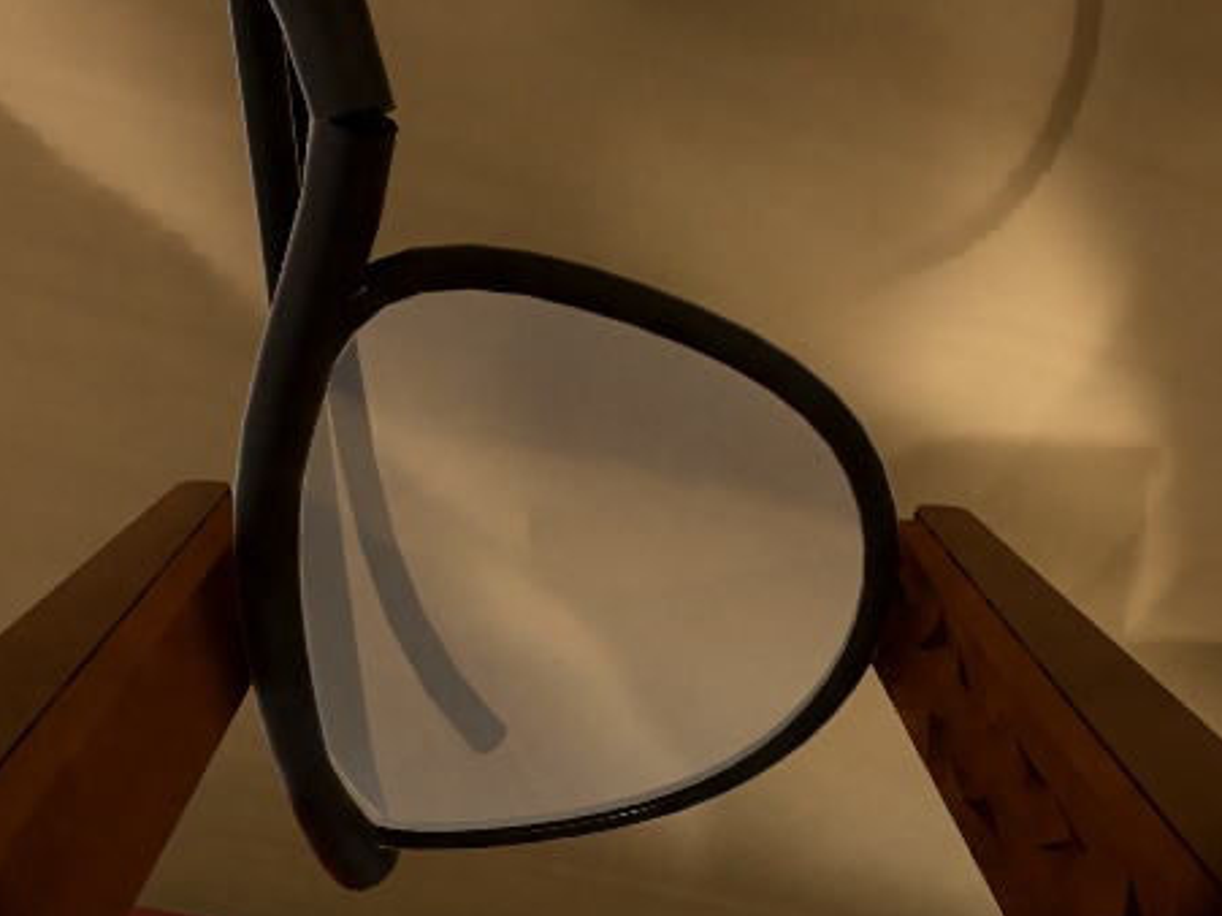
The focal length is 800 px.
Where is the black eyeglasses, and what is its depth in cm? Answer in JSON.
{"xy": [749, 608], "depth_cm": 5.9}
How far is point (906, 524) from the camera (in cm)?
6.3
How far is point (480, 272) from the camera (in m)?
0.046
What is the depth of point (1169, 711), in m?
0.044
